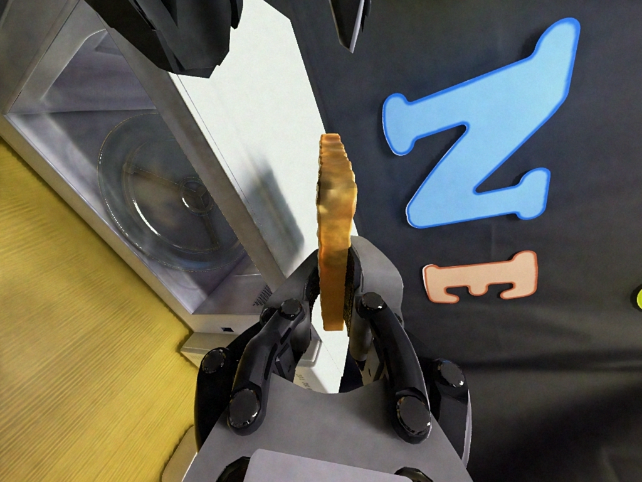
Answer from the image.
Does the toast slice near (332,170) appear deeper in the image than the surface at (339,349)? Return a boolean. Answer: false
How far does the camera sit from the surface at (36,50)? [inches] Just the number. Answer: 5.6
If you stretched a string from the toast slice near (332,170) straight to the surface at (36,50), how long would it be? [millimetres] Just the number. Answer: 230
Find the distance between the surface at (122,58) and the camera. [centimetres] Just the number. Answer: 22.5
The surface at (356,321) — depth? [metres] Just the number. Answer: 0.083
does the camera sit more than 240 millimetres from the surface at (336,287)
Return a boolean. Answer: false
